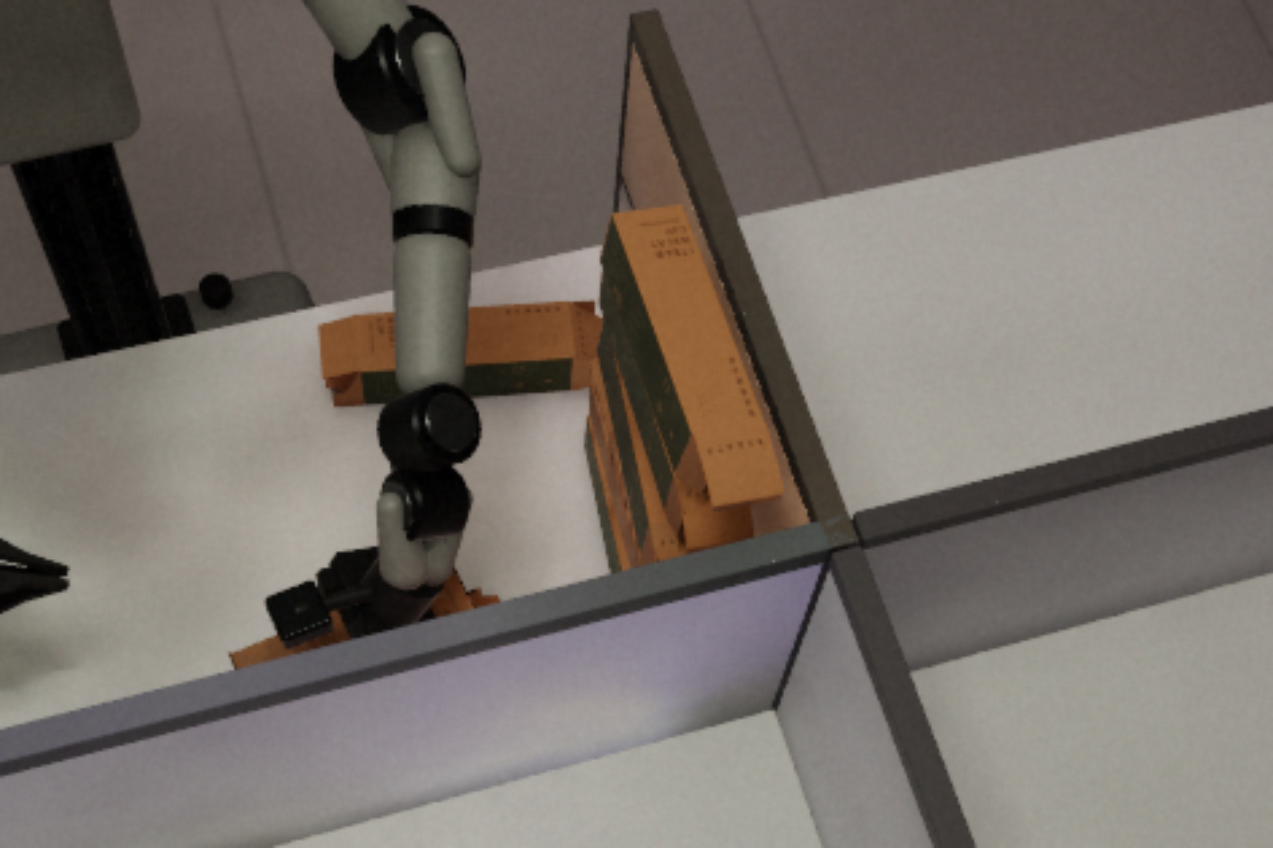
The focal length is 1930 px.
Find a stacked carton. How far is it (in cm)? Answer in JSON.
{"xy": [709, 450], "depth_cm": 144.3}
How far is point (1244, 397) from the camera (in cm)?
197.9
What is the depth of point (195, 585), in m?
1.775
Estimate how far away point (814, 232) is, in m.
1.996
